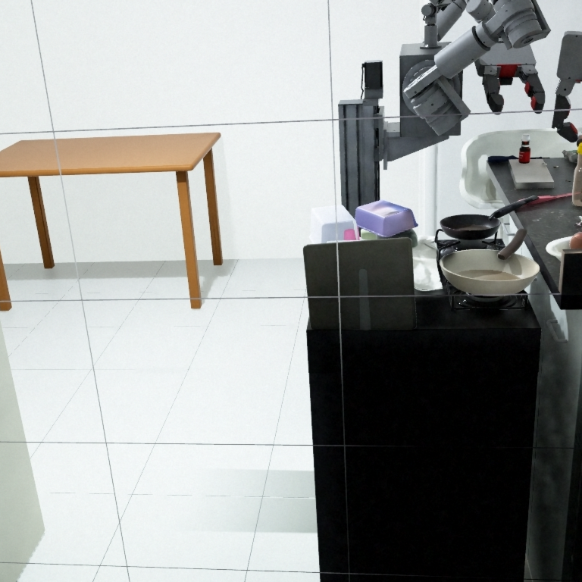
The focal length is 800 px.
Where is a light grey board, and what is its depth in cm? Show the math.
Pixel: (533, 178)
Endpoints: (511, 173), (550, 173)
Size in pixels = 550 − 511 = 39 px
True size ≈ 10.4 cm
Depth = focal length × true size ÷ size in pixels = 800 × 10.4 ÷ 39 = 213.3 cm
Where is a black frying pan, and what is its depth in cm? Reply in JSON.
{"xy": [475, 223], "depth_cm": 203.8}
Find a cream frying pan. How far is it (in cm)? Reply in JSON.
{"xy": [471, 276], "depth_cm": 172.8}
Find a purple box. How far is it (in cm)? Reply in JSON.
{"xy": [373, 219], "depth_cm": 199.9}
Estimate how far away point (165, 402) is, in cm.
331.2
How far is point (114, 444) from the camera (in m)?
3.045
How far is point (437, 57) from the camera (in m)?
2.055
